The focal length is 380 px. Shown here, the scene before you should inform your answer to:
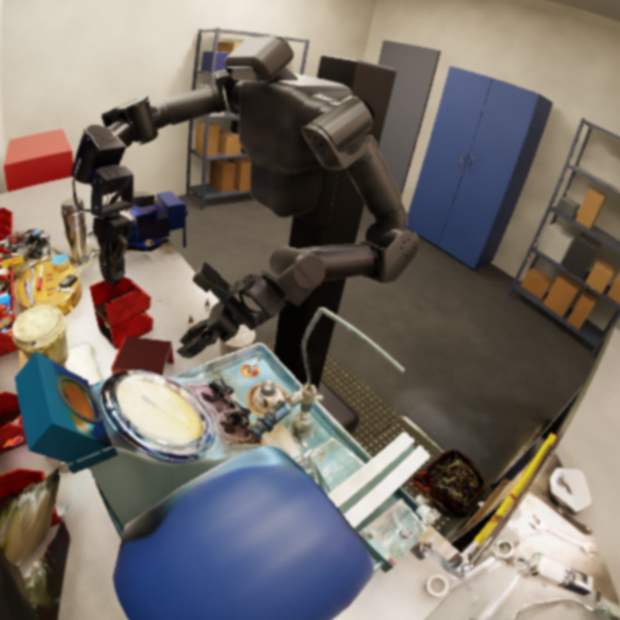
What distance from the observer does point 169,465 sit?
47.3 centimetres

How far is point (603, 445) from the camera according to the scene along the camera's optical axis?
2.831 feet

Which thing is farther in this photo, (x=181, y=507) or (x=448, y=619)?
(x=448, y=619)

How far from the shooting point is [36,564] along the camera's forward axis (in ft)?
1.487

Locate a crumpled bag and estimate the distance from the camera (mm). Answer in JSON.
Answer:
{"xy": [37, 499], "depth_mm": 482}

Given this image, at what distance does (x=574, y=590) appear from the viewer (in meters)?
0.514

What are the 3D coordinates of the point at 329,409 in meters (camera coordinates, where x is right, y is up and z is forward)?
(0.088, -0.457, 1.704)

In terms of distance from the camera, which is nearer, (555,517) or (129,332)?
(555,517)

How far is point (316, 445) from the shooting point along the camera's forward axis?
0.657 meters

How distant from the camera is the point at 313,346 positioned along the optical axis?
147.1 cm

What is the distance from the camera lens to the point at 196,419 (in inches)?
22.99

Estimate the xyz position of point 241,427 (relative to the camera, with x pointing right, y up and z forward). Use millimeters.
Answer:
(-122, -206, 643)

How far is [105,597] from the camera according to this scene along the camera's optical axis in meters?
0.453

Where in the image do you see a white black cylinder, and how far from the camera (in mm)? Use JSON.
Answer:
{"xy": [573, 577], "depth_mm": 529}

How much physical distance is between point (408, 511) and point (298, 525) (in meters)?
0.299

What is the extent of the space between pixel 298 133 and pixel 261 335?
5.528ft

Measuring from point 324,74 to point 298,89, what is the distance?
243mm

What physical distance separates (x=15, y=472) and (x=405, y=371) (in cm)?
211.9

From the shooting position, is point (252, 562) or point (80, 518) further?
point (80, 518)
